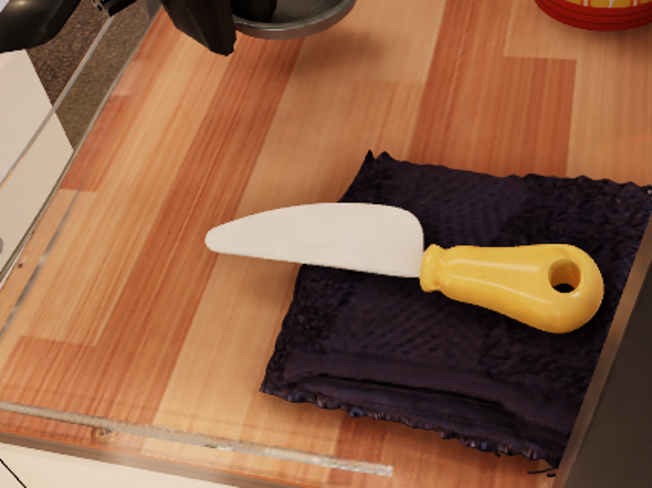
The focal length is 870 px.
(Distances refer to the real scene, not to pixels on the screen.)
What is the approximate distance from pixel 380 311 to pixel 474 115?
0.110 meters

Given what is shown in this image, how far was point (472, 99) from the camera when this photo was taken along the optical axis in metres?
0.352

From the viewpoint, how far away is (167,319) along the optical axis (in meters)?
0.300

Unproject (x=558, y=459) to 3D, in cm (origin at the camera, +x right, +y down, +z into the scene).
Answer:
(6.5, 6.0, 24.3)

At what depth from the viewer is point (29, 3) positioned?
0.512 metres

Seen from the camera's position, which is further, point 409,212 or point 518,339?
point 409,212

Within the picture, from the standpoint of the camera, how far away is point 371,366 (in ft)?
0.858

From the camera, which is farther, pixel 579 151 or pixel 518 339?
pixel 579 151

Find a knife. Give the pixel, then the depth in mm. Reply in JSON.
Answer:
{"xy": [351, 226], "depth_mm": 288}

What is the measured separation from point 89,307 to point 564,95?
7.88 inches

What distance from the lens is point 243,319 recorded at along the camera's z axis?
29.6 centimetres

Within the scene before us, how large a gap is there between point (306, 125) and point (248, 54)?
5.7cm

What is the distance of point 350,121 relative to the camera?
35.2 centimetres

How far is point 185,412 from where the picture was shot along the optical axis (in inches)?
10.84

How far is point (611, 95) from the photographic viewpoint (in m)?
0.344

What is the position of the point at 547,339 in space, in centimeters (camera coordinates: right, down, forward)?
(6.6, 2.8, 26.0)

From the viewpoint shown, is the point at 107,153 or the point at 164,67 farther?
the point at 164,67
